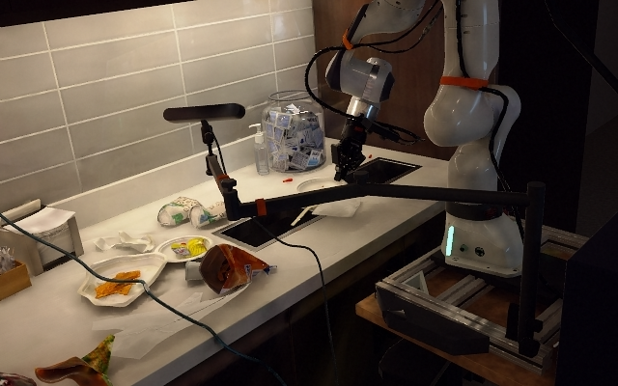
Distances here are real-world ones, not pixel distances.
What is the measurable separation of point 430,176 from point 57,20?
3.896 feet

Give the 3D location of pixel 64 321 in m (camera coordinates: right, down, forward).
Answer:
(-0.528, 0.278, 1.280)

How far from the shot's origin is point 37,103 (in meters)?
1.59

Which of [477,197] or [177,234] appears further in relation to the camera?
[177,234]

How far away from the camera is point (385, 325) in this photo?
128.5 centimetres

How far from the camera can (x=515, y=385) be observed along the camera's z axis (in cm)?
107.1

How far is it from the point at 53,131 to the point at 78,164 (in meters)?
0.12

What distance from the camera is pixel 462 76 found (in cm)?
122.7

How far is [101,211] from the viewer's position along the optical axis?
1771 millimetres

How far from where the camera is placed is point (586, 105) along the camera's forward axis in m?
2.49

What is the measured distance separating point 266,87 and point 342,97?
0.31 metres

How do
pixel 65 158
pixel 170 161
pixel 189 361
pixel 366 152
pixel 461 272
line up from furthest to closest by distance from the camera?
1. pixel 366 152
2. pixel 170 161
3. pixel 65 158
4. pixel 461 272
5. pixel 189 361

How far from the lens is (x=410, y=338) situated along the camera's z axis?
4.063 ft

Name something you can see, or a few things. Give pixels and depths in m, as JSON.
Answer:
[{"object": "clear plastic packaging", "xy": [147, 326], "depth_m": 1.195}, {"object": "patterned paper cup", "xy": [167, 211], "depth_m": 1.688}, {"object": "orange snack pack", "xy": [214, 256], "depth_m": 1.340}]

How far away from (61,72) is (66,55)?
49 millimetres

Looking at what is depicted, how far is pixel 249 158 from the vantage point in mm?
2156

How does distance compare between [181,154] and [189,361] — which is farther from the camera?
[181,154]

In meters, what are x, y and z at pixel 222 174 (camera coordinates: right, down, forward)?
(-0.166, -0.036, 1.141)
